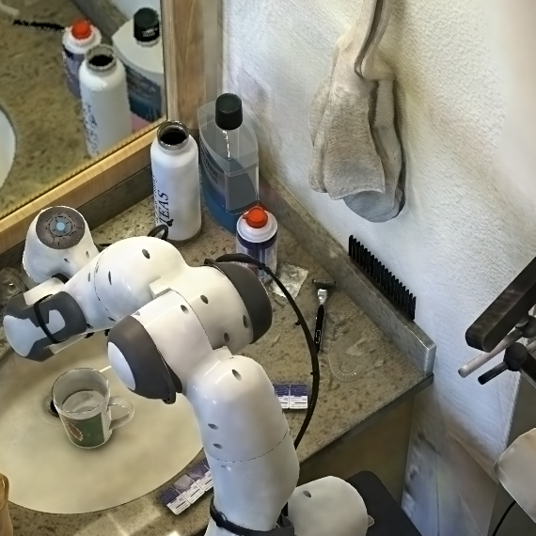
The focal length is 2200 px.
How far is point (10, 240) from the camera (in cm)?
347.6
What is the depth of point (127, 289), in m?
2.775
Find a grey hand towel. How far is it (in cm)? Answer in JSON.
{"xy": [353, 112], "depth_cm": 305.4}
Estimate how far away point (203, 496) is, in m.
3.334
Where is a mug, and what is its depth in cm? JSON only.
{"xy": [92, 403], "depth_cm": 352.4}
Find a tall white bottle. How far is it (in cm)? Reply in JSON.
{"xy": [178, 165], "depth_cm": 341.1}
